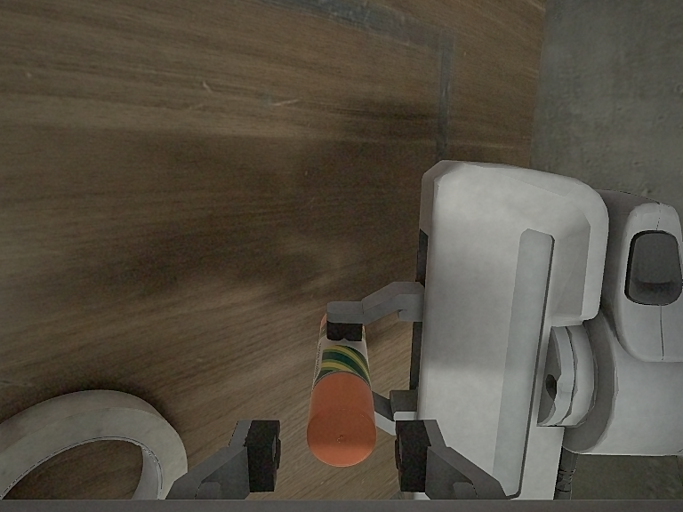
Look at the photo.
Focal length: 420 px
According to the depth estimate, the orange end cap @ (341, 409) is 15.4 cm from the camera.
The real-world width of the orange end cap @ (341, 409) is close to 2.5 cm.
